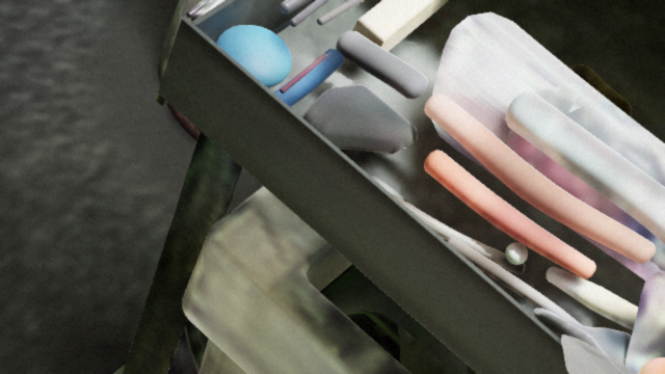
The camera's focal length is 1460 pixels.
(1) Please report the distance between the lens and the off-white rounded bar at x=587, y=293. A rough figure will do. Spell it out.
Solution: Sixty-four centimetres
(2) The spot at x=361, y=295 is further than the spot at x=317, y=229 by how much? A rough figure will do. Spell it out.
Solution: Fifty-five centimetres
(3) Would you say the spot at x=436, y=364 is behind the spot at x=460, y=347, depth-wise, from the camera's view? Reply YES or NO.
Solution: YES
(4) Depth estimate for the spot at x=634, y=366, please. A rough figure will do. Spell it out.
Solution: Sixty centimetres
(5) Taking 34 centimetres as the threshold, is the spot at x=547, y=370 beyond it from the camera? Reply YES or NO.
Solution: YES
